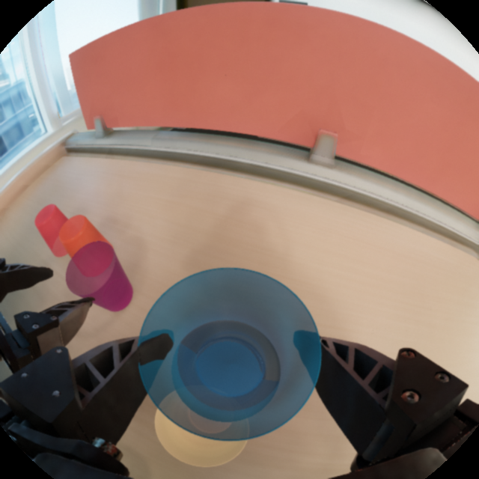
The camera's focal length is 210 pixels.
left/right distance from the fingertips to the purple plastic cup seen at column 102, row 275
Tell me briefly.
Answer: Roughly 195 millimeters left.
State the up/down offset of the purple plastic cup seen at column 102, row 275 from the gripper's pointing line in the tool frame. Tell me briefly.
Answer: About 4 millimeters up.
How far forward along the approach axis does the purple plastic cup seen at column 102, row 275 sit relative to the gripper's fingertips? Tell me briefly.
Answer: 160 millimeters in the pointing direction.
